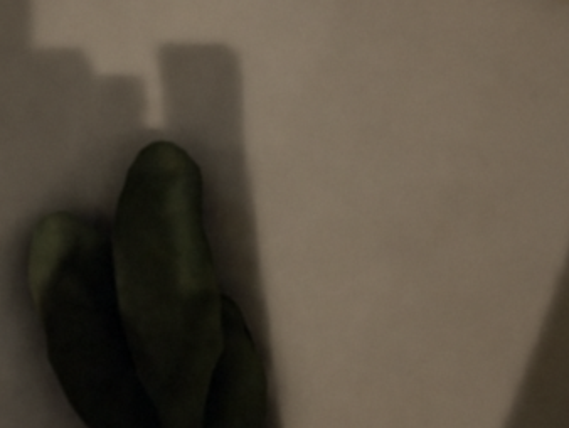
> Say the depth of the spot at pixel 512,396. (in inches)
Around 9.0 inches
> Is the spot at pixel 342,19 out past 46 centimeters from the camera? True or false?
False
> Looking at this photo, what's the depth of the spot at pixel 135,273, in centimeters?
Around 19.4 centimeters
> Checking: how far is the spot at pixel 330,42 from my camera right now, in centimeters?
Around 23.5 centimeters
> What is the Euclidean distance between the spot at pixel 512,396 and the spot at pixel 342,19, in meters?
Around 0.121 meters
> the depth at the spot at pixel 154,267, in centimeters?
Around 19.4 centimeters
